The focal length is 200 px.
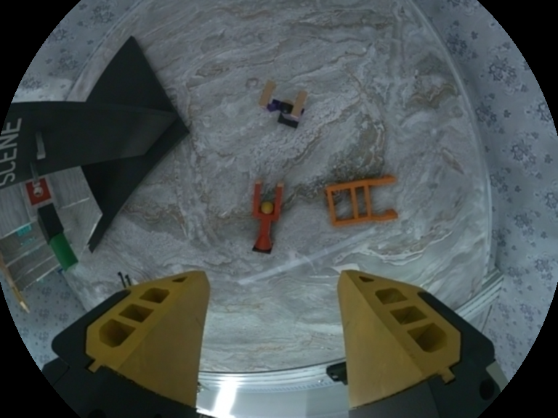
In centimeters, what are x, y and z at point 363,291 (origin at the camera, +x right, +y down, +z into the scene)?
(3.0, 2.9, 6.1)

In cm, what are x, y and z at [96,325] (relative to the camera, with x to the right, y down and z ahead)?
(-5.2, 3.3, 3.2)

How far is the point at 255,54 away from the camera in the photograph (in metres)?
0.161

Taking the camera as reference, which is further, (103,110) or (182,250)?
(182,250)

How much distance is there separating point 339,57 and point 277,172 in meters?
0.139

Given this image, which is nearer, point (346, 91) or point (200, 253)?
point (346, 91)

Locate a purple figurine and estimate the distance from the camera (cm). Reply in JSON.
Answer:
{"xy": [293, 112], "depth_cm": 10.9}

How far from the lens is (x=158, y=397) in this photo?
0.031m

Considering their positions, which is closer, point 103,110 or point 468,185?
point 103,110

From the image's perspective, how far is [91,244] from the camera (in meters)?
0.268

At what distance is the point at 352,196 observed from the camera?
188mm

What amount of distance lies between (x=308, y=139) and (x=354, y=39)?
0.126 m

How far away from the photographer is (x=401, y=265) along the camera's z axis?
213 mm

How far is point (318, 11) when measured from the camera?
0.444ft

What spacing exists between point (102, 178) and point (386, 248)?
407mm

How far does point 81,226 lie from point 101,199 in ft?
0.290

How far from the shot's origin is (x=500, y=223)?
20.0 centimetres

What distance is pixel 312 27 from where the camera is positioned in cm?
14.4
